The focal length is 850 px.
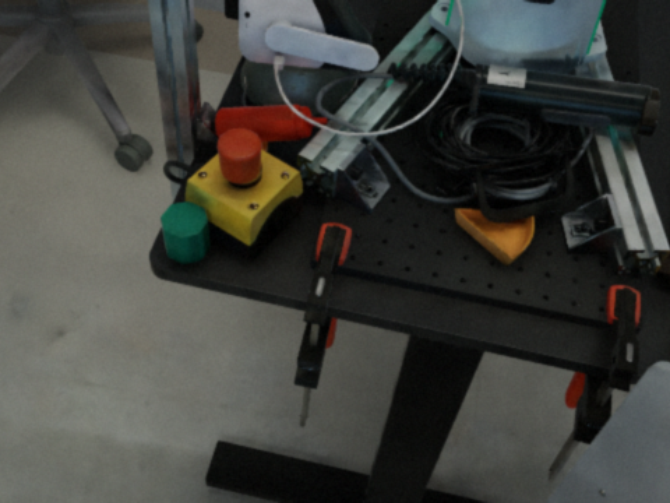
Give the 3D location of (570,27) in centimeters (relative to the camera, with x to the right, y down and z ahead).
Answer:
(22.9, -21.8, 82.5)

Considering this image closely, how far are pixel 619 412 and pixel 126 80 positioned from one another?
150.5cm

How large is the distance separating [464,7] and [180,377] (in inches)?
34.92

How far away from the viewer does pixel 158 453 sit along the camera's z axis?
141.2 cm

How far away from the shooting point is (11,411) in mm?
1438

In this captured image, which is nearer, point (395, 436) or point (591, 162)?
point (591, 162)

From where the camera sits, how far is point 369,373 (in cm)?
152.2

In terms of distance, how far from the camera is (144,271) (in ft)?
5.30

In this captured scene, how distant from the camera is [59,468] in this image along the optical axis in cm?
138.7

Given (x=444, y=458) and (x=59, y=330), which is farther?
(x=59, y=330)

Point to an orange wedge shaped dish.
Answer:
[507, 234]

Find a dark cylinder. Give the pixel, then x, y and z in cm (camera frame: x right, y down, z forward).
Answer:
[518, 88], at (17.8, -15.7, 82.1)

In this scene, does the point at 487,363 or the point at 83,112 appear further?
the point at 83,112

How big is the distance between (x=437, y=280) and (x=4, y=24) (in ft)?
4.53

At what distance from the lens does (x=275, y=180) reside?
762 millimetres

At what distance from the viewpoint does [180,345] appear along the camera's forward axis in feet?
5.02

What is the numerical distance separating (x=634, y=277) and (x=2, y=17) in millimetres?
1474

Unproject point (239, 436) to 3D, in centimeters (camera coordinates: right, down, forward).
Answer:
(-16.0, 31.0, 143.8)

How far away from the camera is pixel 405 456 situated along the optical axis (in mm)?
1163
